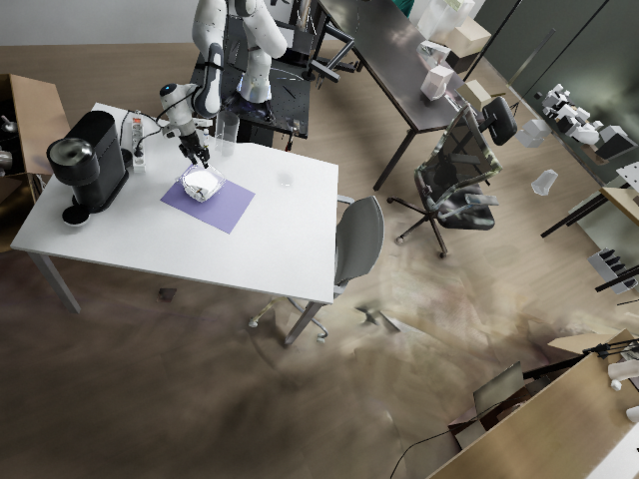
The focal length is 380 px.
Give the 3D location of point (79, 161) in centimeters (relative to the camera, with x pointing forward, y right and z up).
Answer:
(124.7, -79.7, 26.0)

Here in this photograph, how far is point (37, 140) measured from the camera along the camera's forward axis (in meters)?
1.864

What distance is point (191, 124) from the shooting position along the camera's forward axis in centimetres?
147.4

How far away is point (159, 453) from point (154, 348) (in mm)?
497

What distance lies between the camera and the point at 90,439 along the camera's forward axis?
1712 millimetres

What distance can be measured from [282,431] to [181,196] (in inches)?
51.11

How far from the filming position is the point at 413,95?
104.58 inches

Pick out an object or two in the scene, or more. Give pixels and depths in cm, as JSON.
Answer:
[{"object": "white power strip", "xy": [139, 128], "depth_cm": 173.9}, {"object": "office chair", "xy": [455, 181], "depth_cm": 229.8}, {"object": "purple mat", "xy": [231, 206], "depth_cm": 169.1}, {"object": "black appliance", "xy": [91, 172], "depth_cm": 129.9}, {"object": "clear container", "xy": [224, 128], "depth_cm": 167.8}, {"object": "clear box", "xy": [200, 186], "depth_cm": 160.7}]

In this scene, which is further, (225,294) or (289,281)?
(225,294)

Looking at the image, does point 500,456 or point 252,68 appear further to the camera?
point 252,68

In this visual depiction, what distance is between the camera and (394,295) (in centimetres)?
259.8

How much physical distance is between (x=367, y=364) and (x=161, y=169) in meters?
1.589

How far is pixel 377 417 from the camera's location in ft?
7.010

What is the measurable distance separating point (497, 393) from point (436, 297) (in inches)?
30.39

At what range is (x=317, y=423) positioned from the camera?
2.026 m

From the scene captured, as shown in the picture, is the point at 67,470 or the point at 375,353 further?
the point at 375,353

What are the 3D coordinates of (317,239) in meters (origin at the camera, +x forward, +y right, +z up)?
(1.738, -0.012, 0.002)

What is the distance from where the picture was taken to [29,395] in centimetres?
173.1
